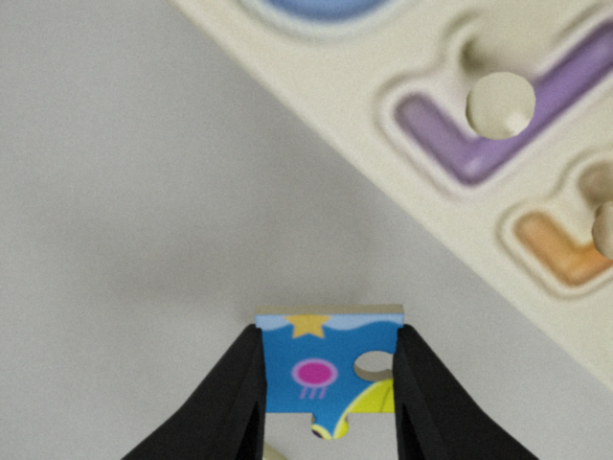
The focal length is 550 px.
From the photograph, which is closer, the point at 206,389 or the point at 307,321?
the point at 206,389

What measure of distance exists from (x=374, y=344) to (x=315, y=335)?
0.012 metres

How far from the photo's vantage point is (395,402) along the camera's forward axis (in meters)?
0.110

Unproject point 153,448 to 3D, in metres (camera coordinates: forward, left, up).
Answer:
(0.068, 0.019, -0.027)

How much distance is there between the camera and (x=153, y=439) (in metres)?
0.070

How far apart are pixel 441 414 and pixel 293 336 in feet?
0.126

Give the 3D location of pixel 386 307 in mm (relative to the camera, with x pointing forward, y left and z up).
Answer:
(105, -15, -15)

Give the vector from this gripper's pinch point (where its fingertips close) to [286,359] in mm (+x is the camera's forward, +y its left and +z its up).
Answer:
(-2, 9, -2)

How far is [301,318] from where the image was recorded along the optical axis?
105 millimetres

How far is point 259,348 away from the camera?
102mm

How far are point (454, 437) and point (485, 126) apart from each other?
0.157ft

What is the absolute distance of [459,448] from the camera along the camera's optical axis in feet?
0.221

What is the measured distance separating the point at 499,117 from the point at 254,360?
0.057m

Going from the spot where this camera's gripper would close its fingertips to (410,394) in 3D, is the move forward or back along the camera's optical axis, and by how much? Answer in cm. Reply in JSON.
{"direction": "back", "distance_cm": 2.2}

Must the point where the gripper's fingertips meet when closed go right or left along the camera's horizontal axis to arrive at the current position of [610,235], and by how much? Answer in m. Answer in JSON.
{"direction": "right", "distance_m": 0.050}

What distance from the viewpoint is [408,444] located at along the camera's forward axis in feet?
0.321

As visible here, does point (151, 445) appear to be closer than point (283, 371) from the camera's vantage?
Yes

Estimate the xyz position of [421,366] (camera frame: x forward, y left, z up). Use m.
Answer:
(0.089, -0.019, -0.022)

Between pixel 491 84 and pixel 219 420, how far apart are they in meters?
0.064

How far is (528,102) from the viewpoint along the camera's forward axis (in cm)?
8.6

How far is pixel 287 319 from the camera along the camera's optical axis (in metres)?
0.105

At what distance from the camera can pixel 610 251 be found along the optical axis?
100 millimetres

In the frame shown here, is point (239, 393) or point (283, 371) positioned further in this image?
point (283, 371)

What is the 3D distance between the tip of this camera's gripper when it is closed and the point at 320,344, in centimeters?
0.5
